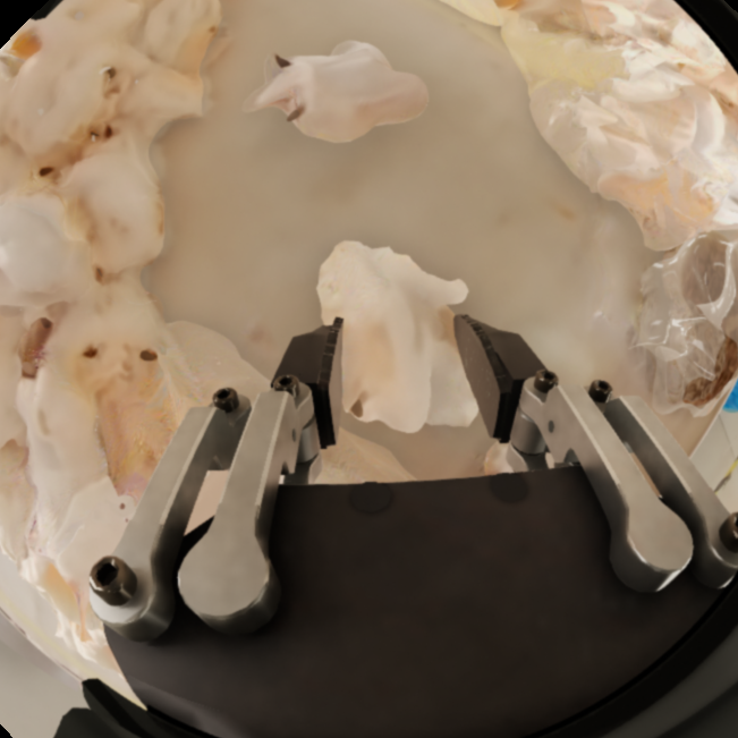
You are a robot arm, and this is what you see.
front-most of the spot at column 319, row 660, the spot at column 621, row 127: The spot at column 319, row 660
the spot at column 351, row 477 z-depth: 5.2 inches
deeper of the spot at column 119, row 403 and the spot at column 60, row 508: The spot at column 119, row 403
